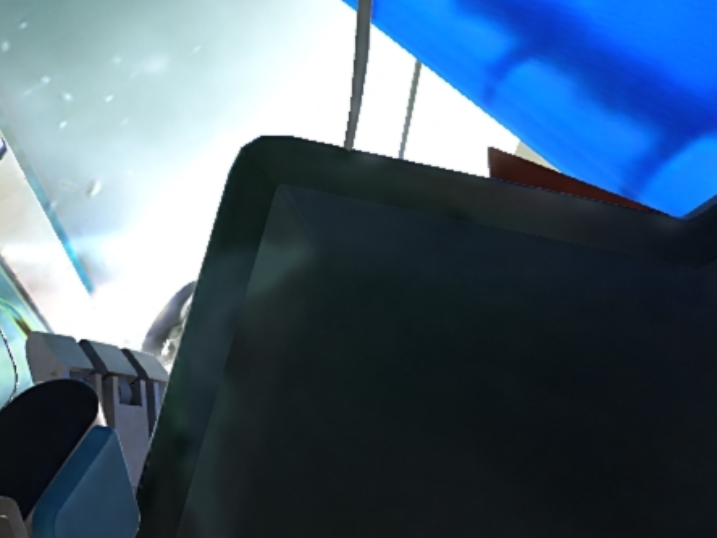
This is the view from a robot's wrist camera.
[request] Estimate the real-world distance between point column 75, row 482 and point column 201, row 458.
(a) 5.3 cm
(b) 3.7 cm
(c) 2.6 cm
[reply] c
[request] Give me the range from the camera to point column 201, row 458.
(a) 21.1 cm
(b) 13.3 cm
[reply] b
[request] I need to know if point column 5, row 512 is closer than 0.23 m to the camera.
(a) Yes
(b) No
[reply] a
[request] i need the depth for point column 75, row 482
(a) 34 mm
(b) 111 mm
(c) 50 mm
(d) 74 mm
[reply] b
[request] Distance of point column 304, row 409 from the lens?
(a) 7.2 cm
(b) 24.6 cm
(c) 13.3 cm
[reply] c
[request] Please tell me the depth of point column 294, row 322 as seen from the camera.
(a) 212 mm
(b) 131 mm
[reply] b
